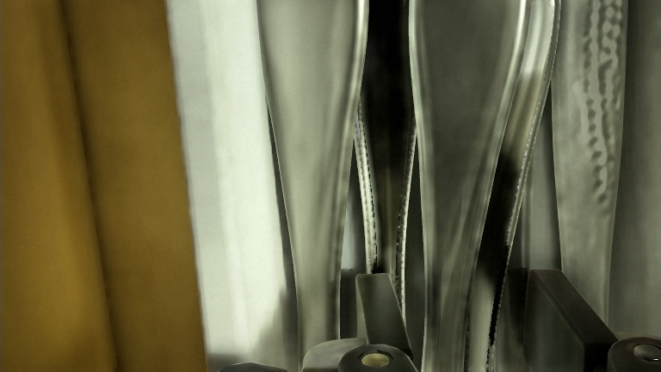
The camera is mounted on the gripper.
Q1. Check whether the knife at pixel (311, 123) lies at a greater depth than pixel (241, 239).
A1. yes

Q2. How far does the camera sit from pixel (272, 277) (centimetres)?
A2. 15.8 centimetres

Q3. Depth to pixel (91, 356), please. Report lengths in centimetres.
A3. 16.2 centimetres

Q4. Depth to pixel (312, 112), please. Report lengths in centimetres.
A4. 15.4 centimetres

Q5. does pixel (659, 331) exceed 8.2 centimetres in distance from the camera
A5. yes

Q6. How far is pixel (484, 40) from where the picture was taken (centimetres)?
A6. 14.5 centimetres

